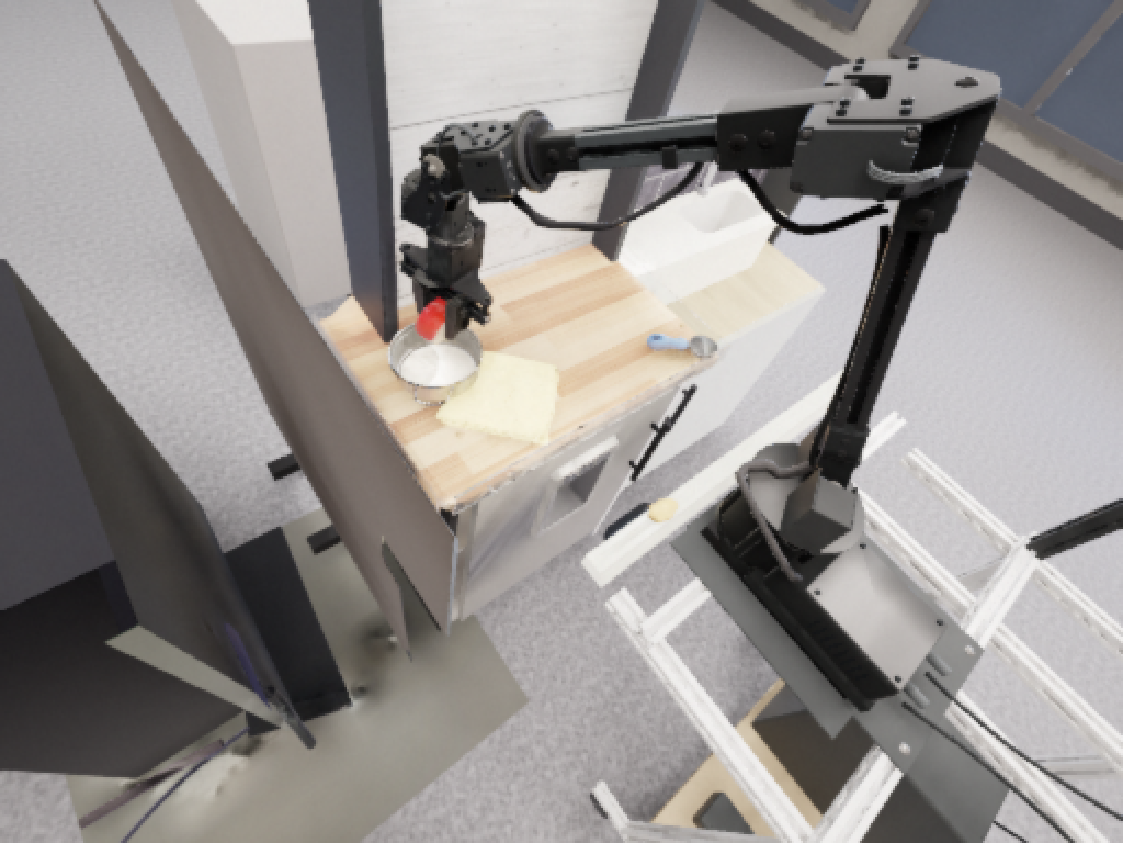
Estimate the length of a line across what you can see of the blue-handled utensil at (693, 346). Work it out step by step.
Actual span: about 9.4 cm
Edges: (647, 345), (719, 348)
Span in the image = sqrt((719 - 647)^2 + (348 - 345)^2) = 72 px
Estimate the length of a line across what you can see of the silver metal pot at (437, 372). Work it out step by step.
Actual span: about 9.5 cm
Edges: (388, 361), (479, 369)
Span in the image = sqrt((479 - 388)^2 + (369 - 361)^2) = 91 px
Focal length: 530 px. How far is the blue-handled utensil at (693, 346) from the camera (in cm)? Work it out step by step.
Depth = focal length * actual span / span in the image = 530 * 9.4 / 72 = 69.2 cm
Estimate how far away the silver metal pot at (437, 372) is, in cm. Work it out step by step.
Depth = focal length * actual span / span in the image = 530 * 9.5 / 91 = 55.3 cm
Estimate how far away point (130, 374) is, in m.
1.165
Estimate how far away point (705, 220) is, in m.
0.944
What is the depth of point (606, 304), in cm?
69.2
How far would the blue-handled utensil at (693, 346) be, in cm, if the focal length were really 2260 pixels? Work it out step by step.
Depth = focal length * actual span / span in the image = 2260 * 9.4 / 72 = 295.1 cm
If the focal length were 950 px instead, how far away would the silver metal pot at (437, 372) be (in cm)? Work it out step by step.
Depth = focal length * actual span / span in the image = 950 * 9.5 / 91 = 99.2 cm
